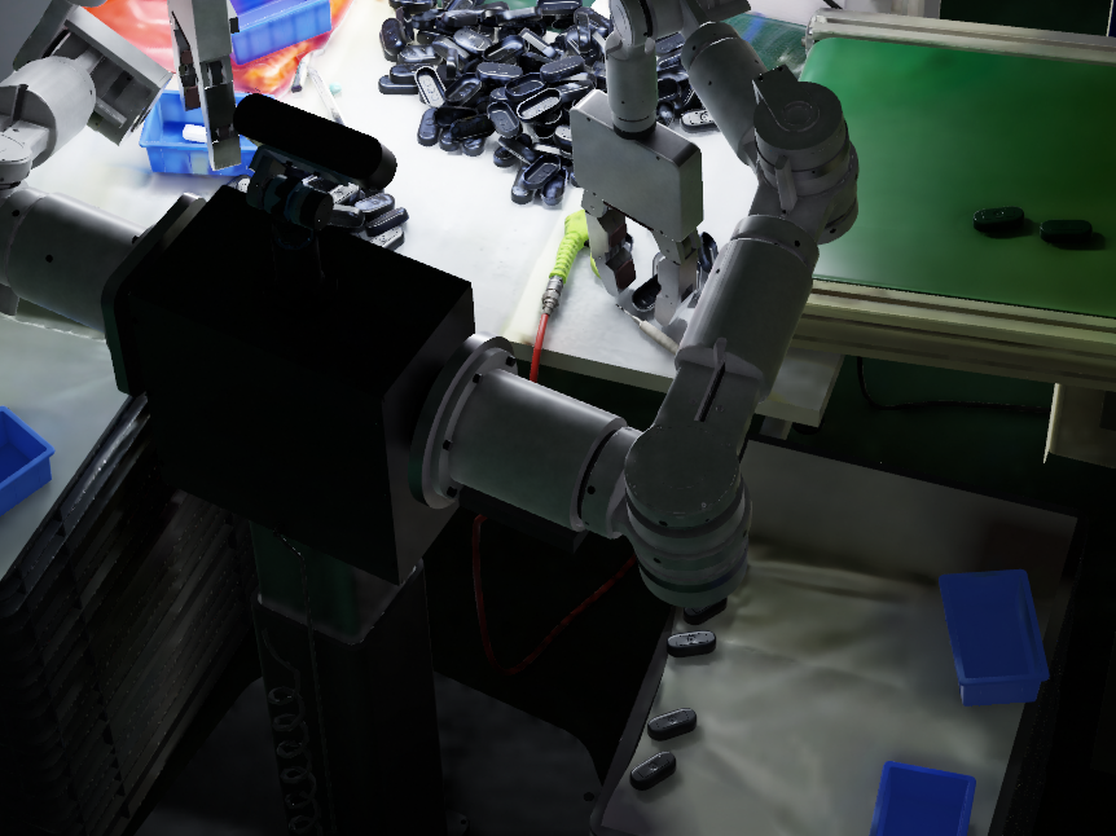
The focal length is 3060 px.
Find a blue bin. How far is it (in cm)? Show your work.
Position in the image: (983, 614)
Endpoints: (983, 572), (1008, 703)
Apparent span = √((1008 − 983)² + (703 − 572)²) = 133 px
Physical span ≈ 15.4 cm
Depth = focal length × physical span / apparent span = 3060 × 15.4 / 133 = 354.3 cm
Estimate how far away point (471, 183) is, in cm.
366.1
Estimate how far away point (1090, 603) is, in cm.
412.6
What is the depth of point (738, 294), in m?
2.800
